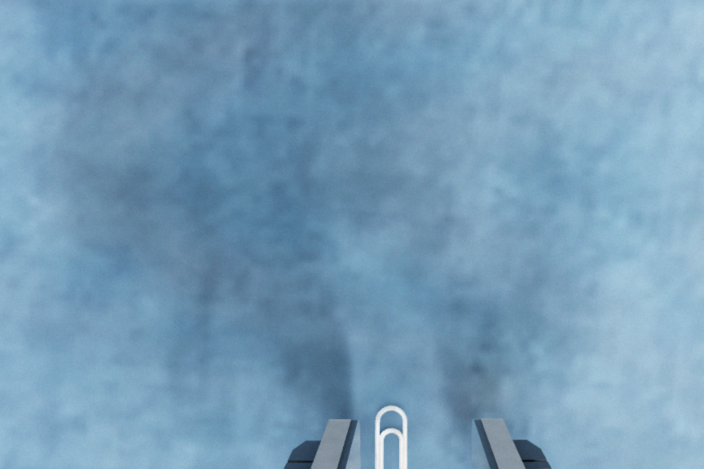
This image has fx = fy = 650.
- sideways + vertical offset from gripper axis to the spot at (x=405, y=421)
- Left by 0.3cm, then up by 0.3cm
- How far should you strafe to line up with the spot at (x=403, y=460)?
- Left by 0.3cm
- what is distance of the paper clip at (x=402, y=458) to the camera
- Approximately 16.7cm
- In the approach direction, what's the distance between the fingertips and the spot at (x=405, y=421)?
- Approximately 2.1cm
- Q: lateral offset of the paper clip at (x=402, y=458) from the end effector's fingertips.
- Left by 0.3cm
